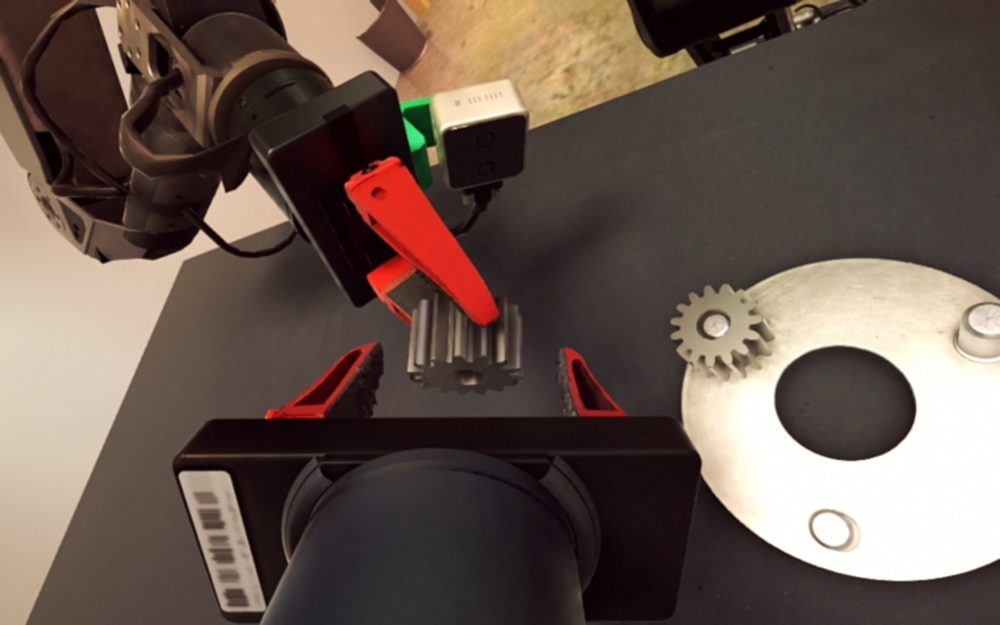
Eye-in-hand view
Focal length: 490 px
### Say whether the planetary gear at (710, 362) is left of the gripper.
No.

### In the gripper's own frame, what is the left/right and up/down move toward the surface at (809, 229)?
Right: 17.3 cm and up: 2.9 cm.

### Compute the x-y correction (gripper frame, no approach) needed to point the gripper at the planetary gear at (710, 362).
Right: 10.9 cm and down: 2.2 cm.

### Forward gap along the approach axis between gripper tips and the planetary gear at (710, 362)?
2.8 cm.

